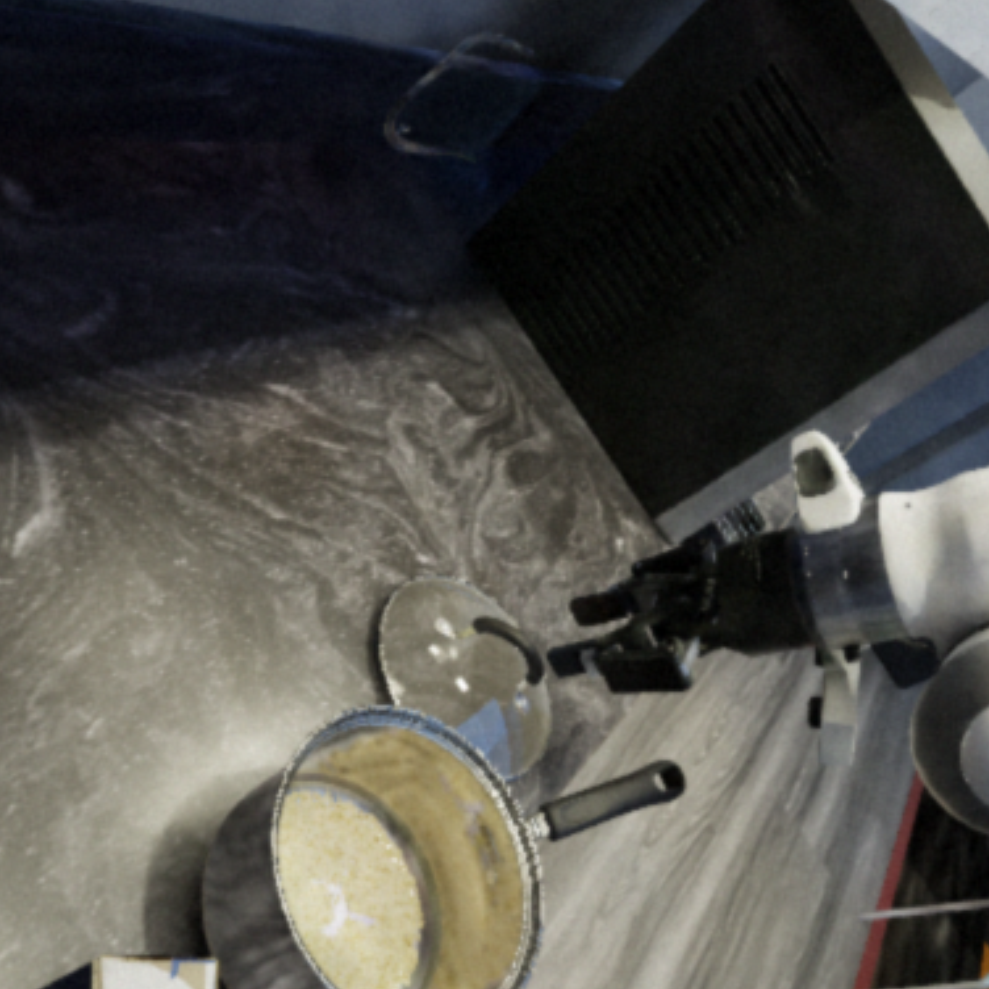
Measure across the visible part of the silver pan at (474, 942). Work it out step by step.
True size ≈ 17.4 cm
Opposite edges: (293, 755), (539, 951)
Size in pixels = sqrt((539 - 293)^2 + (951 - 755)^2) = 315 px
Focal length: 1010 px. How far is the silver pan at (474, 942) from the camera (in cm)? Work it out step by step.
Depth = focal length * true size / size in pixels = 1010 * 17.4 / 315 = 55.8 cm
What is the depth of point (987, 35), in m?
0.754
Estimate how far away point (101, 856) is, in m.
0.507
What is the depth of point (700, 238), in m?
0.941
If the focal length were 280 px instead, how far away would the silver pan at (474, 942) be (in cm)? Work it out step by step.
Depth = focal length * true size / size in pixels = 280 * 17.4 / 315 = 15.5 cm
